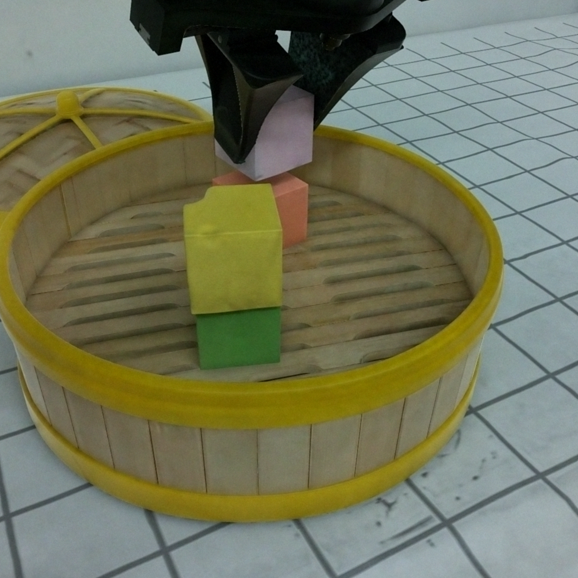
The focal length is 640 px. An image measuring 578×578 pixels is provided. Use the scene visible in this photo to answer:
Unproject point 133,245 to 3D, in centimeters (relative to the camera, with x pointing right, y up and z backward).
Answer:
(-8.3, 2.3, -34.0)

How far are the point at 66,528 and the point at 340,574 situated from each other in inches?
3.97

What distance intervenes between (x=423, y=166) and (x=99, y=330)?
0.181m

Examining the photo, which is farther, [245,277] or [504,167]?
[504,167]

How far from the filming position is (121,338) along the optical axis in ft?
0.934

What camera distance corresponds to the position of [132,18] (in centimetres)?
21.9

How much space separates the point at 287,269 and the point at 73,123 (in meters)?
0.218

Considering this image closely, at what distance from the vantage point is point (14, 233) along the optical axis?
10.97 inches

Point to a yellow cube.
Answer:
(239,252)

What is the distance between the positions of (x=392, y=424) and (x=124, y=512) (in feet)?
0.348

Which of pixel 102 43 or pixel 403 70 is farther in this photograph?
pixel 403 70

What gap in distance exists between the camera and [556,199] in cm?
43.6

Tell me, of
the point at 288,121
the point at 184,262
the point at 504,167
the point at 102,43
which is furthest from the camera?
the point at 102,43

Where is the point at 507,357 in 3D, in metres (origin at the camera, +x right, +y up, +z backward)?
(0.106, -0.033, -0.313)

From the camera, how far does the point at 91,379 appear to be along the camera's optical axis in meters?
0.212

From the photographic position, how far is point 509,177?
0.460m

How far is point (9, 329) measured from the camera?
0.773ft

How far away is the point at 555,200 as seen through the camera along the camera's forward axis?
17.15 inches
